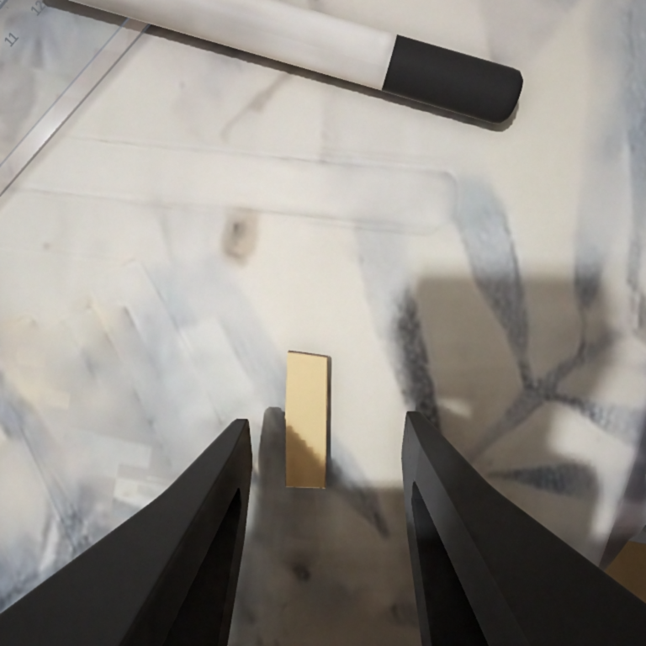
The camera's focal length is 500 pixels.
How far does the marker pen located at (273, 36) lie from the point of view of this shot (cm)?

Approx. 11.1 cm.

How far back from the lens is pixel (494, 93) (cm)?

Approx. 11.2 cm.

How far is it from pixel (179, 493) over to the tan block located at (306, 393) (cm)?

Approx. 5.0 cm.

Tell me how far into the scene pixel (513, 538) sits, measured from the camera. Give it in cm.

Approx. 6.2 cm.

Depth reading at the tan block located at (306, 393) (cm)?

Approx. 12.3 cm.

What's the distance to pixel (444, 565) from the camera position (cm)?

Approx. 9.2 cm.

